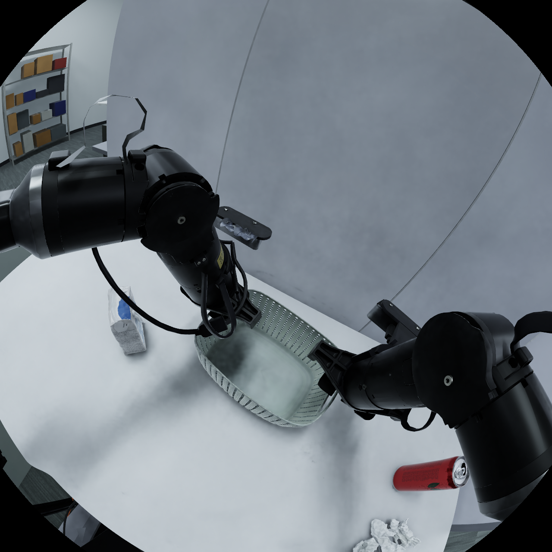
Input: Distance of the red soda can located at 413,482 relative to the surface at 144,415? Reply in plain English.
Output: About 45.2 cm.
Input: camera to the surface at 144,415 distance pls
Reply in plain English.
Output: Around 26.8 cm.
Input: Measure the surface at 193,243 to the surface at 397,190, straight line. Reply in plain English.
Output: That's roughly 29.2 cm.
Input: please estimate depth for the surface at 193,243
Reply in plain English.
Output: About 16.0 cm.
